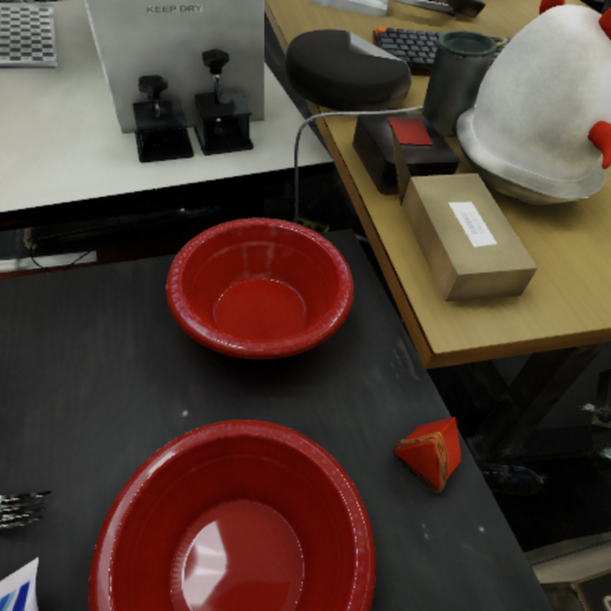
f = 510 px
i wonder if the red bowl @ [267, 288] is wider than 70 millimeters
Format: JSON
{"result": true}
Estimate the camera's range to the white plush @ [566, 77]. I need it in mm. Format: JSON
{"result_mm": 532}
